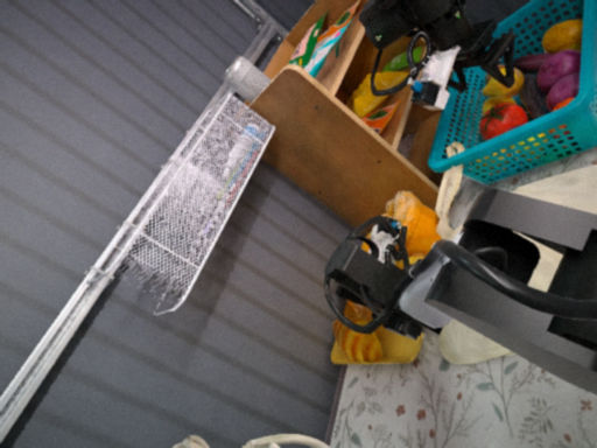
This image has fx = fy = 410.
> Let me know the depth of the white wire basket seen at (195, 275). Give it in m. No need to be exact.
around 0.56 m
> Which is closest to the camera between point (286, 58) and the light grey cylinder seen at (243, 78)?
the light grey cylinder seen at (243, 78)
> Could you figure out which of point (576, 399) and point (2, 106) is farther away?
point (2, 106)
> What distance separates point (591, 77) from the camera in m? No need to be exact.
around 0.53 m
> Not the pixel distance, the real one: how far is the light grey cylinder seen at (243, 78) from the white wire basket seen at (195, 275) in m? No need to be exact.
around 0.38 m
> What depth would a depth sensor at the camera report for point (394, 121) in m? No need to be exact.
around 0.78 m
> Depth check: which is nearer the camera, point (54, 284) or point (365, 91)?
point (54, 284)
